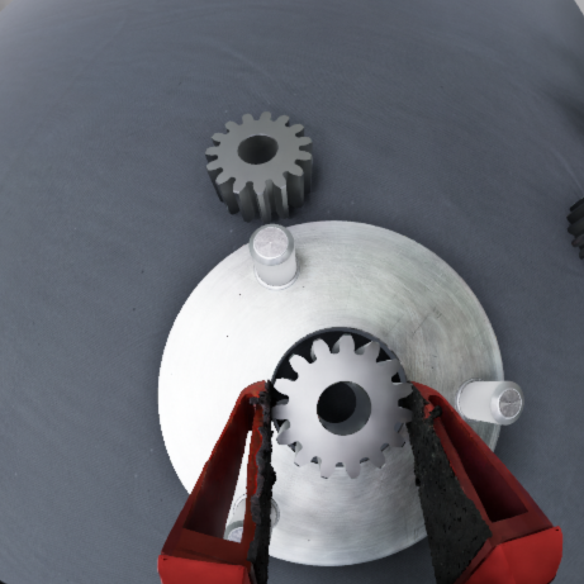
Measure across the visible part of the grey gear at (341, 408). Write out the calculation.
True size ≈ 3.6 cm
Opposite edges: (341, 337), (341, 462)
Size in the image = 462 − 337 = 125 px
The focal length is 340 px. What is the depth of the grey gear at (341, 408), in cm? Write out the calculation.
Distance = focal length × true size ÷ size in the image = 340 × 3.6 ÷ 125 = 9.8 cm
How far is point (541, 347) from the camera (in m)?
0.13
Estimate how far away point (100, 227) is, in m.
0.14
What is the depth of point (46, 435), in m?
0.12
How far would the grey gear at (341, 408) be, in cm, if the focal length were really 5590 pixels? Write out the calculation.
Distance = focal length × true size ÷ size in the image = 5590 × 3.6 ÷ 125 = 161.0 cm
